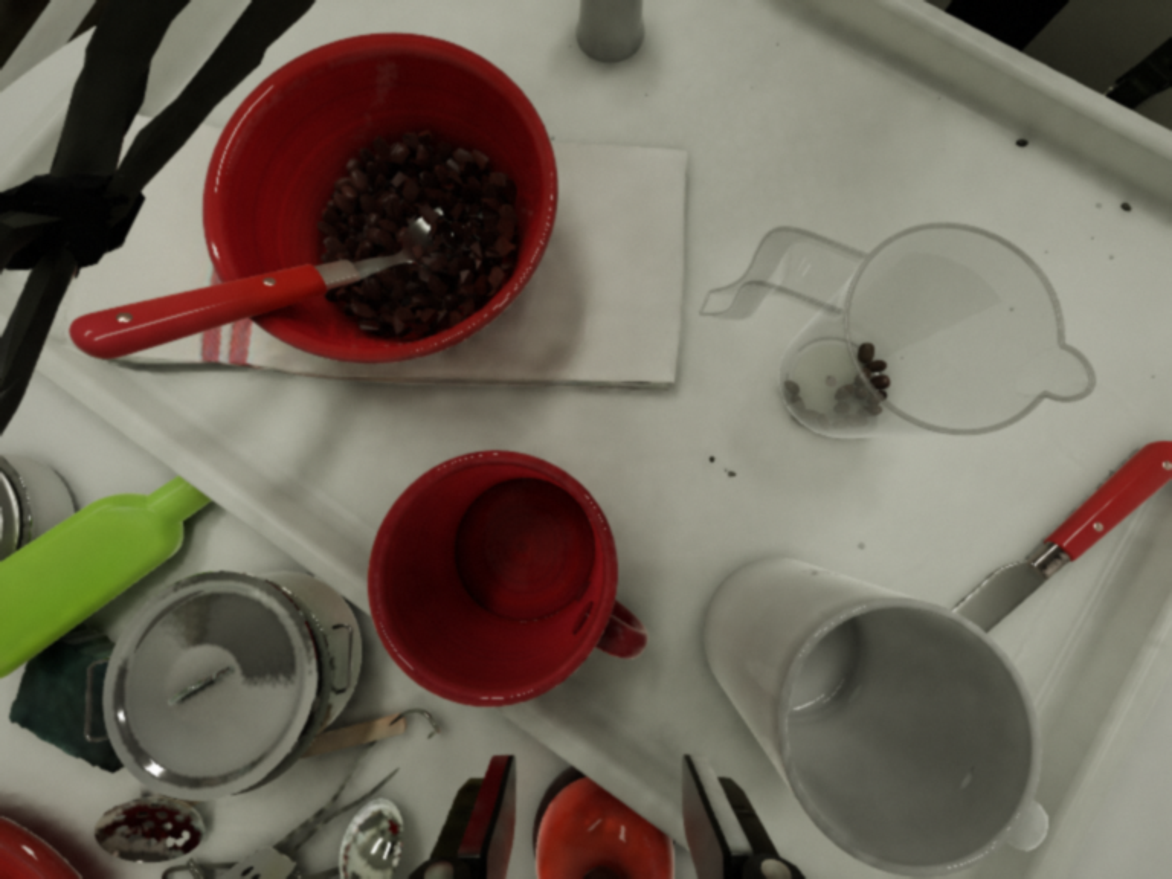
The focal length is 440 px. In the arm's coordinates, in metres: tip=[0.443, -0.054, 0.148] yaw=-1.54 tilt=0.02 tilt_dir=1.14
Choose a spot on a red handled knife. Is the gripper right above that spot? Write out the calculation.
Red handled knife: pixel (1110, 498)
Where the gripper would land: (596, 654)
Gap right in the image ≈ 0.268 m
Gap up in the image ≈ 0.084 m
Image right, in the arm's axes = (cos(yaw), sin(yaw)) = (cos(-1.54), sin(-1.54)) = (0.031, -1.000)
Image up, in the arm's axes = (-sin(yaw), cos(yaw)) = (1.000, 0.031)
Move = gap right * image right + gap up * image up = 0.268 * (0.031, -1.000) + 0.084 * (1.000, 0.031) = (0.092, -0.265) m
New position = tip + move = (0.443, -0.054) + (0.092, -0.265) = (0.535, -0.319) m
Distance to move = sqrt(0.092^2 + (-0.265)^2) = 0.281 m
Lined up (within 0.02 m)? 0.281 >= 0.02, so no
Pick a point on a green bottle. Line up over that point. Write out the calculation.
Green bottle: pixel (41, 585)
Where the gripper would land: (596, 654)
Gap right in the image ≈ -0.262 m
Gap up in the image ≈ 0.040 m
Image right, in the arm's axes = (cos(yaw), sin(yaw)) = (cos(-1.54), sin(-1.54)) = (0.031, -1.000)
Image up, in the arm's axes = (-sin(yaw), cos(yaw)) = (1.000, 0.031)
Move = gap right * image right + gap up * image up = -0.262 * (0.031, -1.000) + 0.040 * (1.000, 0.031) = (0.032, 0.263) m
New position = tip + move = (0.443, -0.054) + (0.032, 0.263) = (0.475, 0.209) m
Distance to move = sqrt(0.032^2 + 0.263^2) = 0.265 m
Already lined up (within 0.02 m)? 0.265 >= 0.02, so no
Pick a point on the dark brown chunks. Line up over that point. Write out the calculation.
Dark brown chunks: pixel (507, 234)
Where the gripper would land: (596, 654)
Gap right in the image ≈ -0.047 m
Gap up in the image ≈ 0.221 m
Image right, in the arm's axes = (cos(yaw), sin(yaw)) = (cos(-1.54), sin(-1.54)) = (0.031, -1.000)
Image up, in the arm's axes = (-sin(yaw), cos(yaw)) = (1.000, 0.031)
Move = gap right * image right + gap up * image up = -0.047 * (0.031, -1.000) + 0.221 * (1.000, 0.031) = (0.220, 0.054) m
New position = tip + move = (0.443, -0.054) + (0.220, 0.054) = (0.663, 0.000) m
Distance to move = sqrt(0.220^2 + 0.054^2) = 0.227 m
Already lined up (within 0.02 m)? 0.227 >= 0.02, so no
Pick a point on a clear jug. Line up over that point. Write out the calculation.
Clear jug: pixel (972, 345)
Where the gripper would land: (596, 654)
Gap right in the image ≈ 0.168 m
Gap up in the image ≈ 0.151 m
Image right, in the arm's axes = (cos(yaw), sin(yaw)) = (cos(-1.54), sin(-1.54)) = (0.031, -1.000)
Image up, in the arm's axes = (-sin(yaw), cos(yaw)) = (1.000, 0.031)
Move = gap right * image right + gap up * image up = 0.168 * (0.031, -1.000) + 0.151 * (1.000, 0.031) = (0.156, -0.163) m
New position = tip + move = (0.443, -0.054) + (0.156, -0.163) = (0.599, -0.217) m
Distance to move = sqrt(0.156^2 + (-0.163)^2) = 0.226 m
Already lined up (within 0.02 m)? 0.226 >= 0.02, so no
